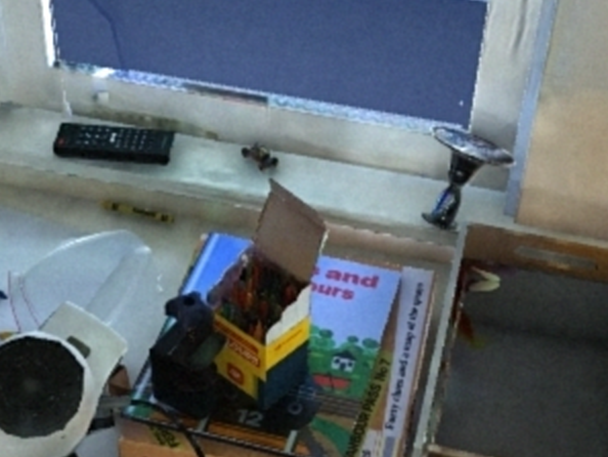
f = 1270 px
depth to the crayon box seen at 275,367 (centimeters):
111.3
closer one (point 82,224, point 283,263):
point 283,263
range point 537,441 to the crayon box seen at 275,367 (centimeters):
26.7
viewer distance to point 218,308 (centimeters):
113.5
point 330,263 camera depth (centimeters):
128.7
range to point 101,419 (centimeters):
108.9
